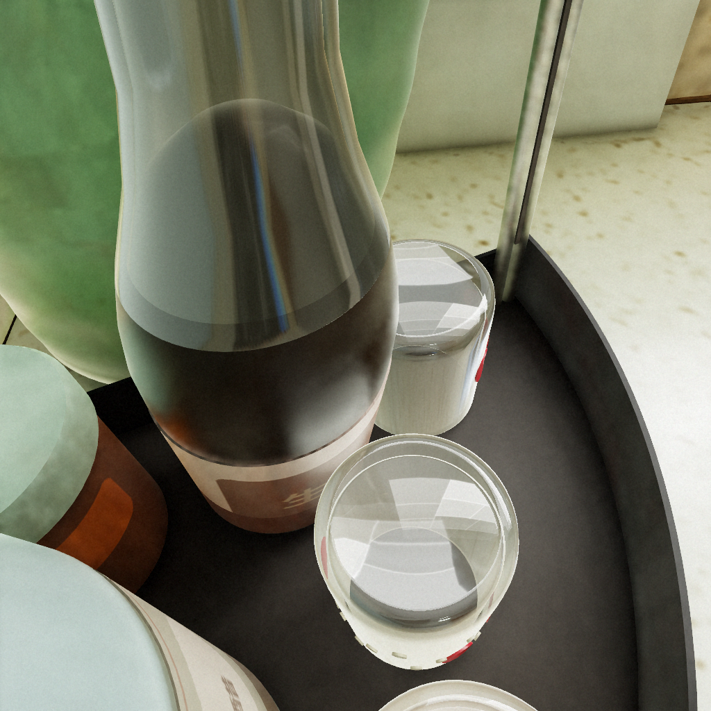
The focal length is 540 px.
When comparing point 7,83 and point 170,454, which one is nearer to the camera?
point 7,83

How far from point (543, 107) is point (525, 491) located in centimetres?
13.9

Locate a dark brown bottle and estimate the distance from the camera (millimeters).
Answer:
(207, 335), 87 millimeters

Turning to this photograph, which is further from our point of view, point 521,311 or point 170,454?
point 521,311

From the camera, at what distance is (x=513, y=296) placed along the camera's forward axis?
0.863ft

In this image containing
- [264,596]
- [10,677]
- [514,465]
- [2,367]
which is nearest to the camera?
[10,677]

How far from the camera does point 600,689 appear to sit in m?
0.167

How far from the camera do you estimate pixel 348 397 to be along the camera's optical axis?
0.364 feet

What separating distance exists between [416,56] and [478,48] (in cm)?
14.9

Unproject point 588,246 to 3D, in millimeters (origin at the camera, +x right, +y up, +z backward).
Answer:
(129, 61, -302)

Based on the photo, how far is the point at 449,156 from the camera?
1.191 feet

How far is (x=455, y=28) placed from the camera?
31.4cm

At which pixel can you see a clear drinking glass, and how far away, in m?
[378,555], 0.131 m

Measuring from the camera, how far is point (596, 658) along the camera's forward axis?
172 mm

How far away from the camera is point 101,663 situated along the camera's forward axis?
0.241 feet

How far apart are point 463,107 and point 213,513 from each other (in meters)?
0.287

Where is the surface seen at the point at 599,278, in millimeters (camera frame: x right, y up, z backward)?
(129, 41, -287)

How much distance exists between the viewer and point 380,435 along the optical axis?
8.92 inches

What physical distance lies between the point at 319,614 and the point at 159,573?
6.2cm
